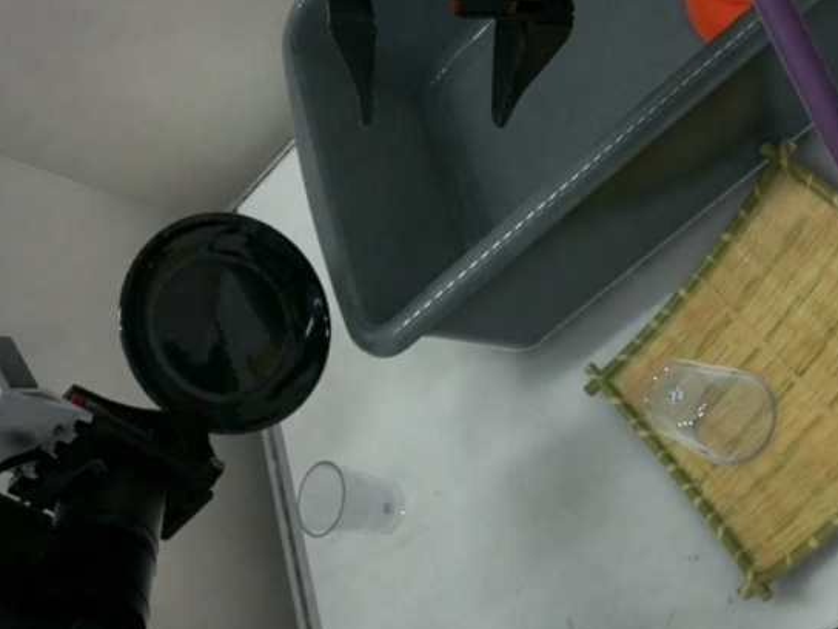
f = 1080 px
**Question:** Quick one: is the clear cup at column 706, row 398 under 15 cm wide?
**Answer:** Yes

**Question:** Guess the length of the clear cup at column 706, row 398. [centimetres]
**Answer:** 9.1

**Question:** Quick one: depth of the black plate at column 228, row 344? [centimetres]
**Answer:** 75.8

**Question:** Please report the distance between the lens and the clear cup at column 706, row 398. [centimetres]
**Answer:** 66.1

